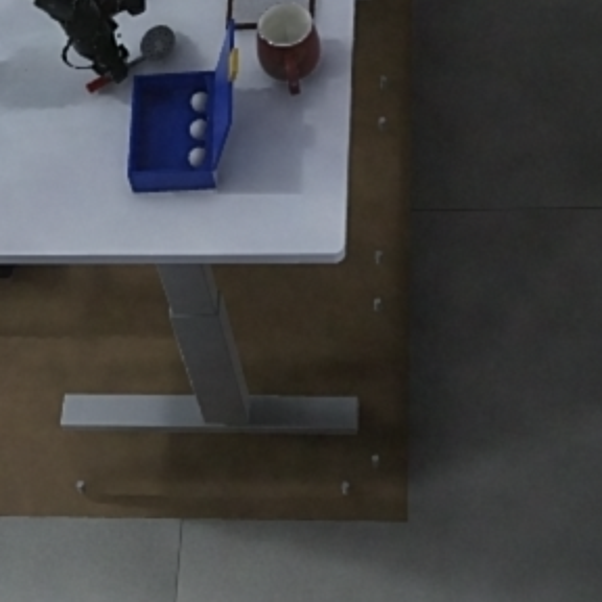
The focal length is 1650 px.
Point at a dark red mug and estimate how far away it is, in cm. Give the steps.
Location: (295, 61)
Edge pixels: (257, 49), (321, 49)
Size in the image = 321 - 257 = 64 px
Real size ~ 9.1 cm
Depth = focal length * real size / size in the image = 1650 * 9.1 / 64 = 234.6 cm
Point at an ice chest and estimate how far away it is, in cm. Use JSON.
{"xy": [155, 99], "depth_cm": 237.5}
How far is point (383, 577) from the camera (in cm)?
275.6
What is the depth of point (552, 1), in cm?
332.4
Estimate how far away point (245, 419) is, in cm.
289.0
